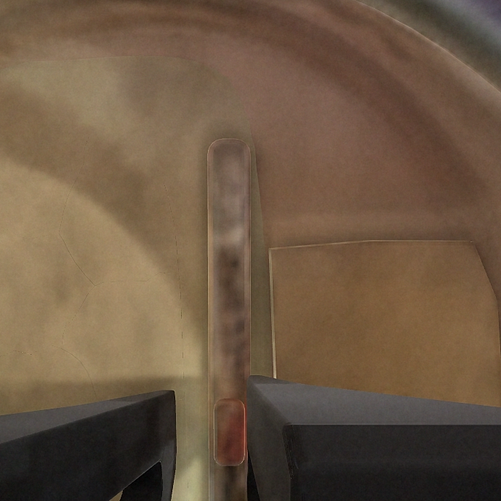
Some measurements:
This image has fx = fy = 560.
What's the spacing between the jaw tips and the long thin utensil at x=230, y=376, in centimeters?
around 1.0 cm
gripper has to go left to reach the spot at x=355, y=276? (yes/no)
no
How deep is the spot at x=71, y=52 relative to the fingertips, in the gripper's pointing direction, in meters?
around 0.019 m
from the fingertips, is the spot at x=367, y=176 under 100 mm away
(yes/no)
yes
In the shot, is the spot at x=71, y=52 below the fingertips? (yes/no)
no
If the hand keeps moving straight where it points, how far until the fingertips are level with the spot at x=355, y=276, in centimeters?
around 1.1 cm
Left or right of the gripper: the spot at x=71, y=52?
left
